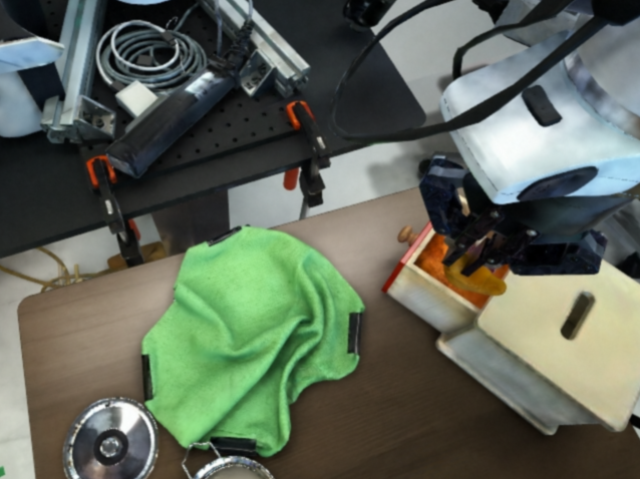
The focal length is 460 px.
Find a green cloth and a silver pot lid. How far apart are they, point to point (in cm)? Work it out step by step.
Green cloth: at (241, 380), depth ~ 49.3 cm
Silver pot lid: at (120, 428), depth ~ 49.1 cm
Offset across the image ~ 13.7 cm
Depth offset = 49.3 - 49.1 = 0.2 cm
Total distance = sqrt(offset across the image**2 + depth offset**2) = sqrt(13.7**2 + 0.2**2) = 13.7 cm
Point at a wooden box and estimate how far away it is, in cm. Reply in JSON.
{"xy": [593, 364], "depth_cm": 43.4}
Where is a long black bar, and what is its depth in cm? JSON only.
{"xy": [187, 100], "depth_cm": 56.7}
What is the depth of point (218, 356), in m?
0.515
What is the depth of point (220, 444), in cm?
48.4
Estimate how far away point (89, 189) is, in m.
0.580
